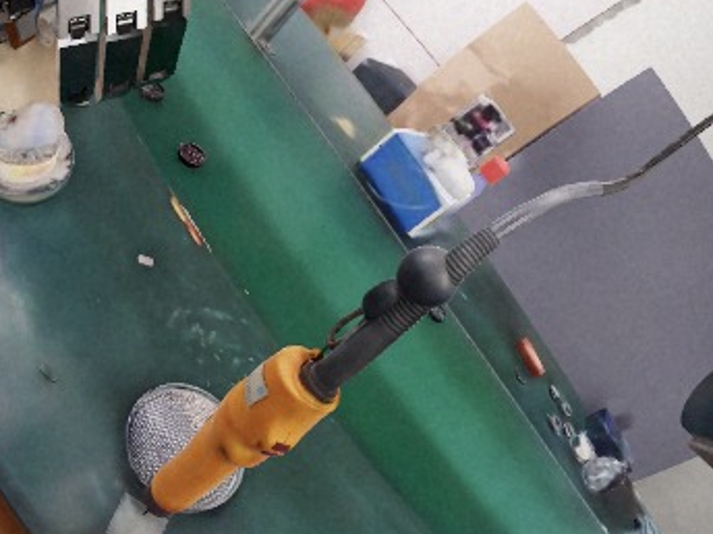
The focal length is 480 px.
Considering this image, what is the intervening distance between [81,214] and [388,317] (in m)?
0.40

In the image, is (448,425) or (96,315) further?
(448,425)

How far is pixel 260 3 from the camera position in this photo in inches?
40.58

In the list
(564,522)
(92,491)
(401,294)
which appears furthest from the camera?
(564,522)

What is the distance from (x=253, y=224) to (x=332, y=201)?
0.19 metres

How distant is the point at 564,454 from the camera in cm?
84.9

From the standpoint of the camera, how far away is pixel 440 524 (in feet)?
1.73

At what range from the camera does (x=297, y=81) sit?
0.93 metres

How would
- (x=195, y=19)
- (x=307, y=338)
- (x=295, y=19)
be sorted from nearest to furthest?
(x=307, y=338) < (x=195, y=19) < (x=295, y=19)

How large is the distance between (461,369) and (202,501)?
0.51 metres

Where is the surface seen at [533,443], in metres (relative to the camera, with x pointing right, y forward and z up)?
(0.324, 0.788, -0.326)

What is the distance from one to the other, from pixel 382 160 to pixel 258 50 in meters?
0.35

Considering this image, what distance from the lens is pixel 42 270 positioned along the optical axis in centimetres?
38.1

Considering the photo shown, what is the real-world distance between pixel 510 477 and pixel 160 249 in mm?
615

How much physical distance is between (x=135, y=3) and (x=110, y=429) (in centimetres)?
33.7

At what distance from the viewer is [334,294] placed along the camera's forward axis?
0.65 meters

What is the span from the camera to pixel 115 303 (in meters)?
0.42

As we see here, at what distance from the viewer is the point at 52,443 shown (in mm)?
308

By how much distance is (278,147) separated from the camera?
2.471 ft

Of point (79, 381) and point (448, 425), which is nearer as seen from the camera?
point (79, 381)

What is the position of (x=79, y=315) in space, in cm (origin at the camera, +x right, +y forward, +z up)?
(-25.5, 38.7, -3.4)

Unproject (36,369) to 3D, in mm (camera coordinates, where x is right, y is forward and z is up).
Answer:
(-272, 332, -71)

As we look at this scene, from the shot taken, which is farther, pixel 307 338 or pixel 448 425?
pixel 448 425
